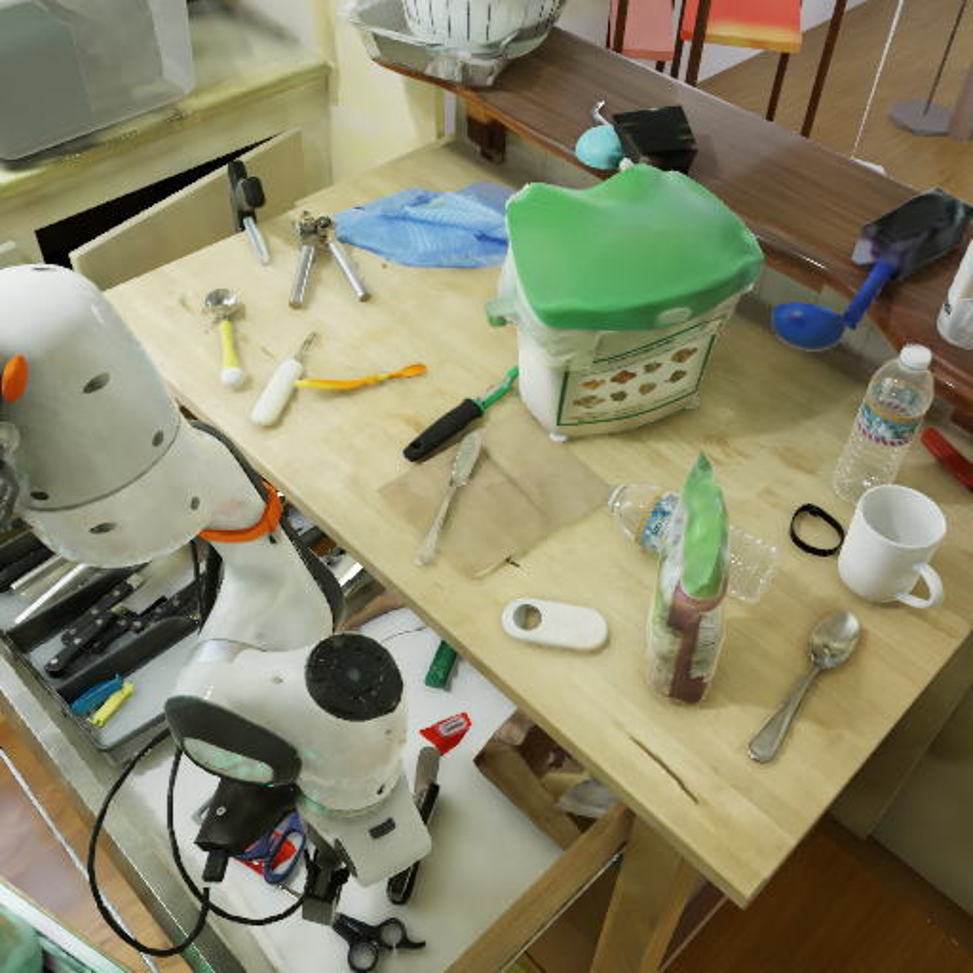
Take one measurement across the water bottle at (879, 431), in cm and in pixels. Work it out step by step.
Physical size ~ 6.0 cm
Edge pixels: (855, 419), (910, 446)
Size in the image = sqrt((910 - 855)**2 + (446 - 419)**2) = 61 px
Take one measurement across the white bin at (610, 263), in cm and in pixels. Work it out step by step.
Physical size ~ 27.1 cm
Edge pixels: (597, 186), (660, 417)
Size in the image = sqrt((660 - 597)**2 + (417 - 186)**2) = 239 px
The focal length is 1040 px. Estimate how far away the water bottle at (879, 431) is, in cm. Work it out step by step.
Depth = focal length * physical size / size in the image = 1040 * 6.0 / 61 = 102.3 cm
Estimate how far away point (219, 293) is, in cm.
134.7
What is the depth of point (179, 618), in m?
1.21
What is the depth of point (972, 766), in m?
1.56
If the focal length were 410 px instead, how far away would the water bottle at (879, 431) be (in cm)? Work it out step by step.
Depth = focal length * physical size / size in the image = 410 * 6.0 / 61 = 40.3 cm
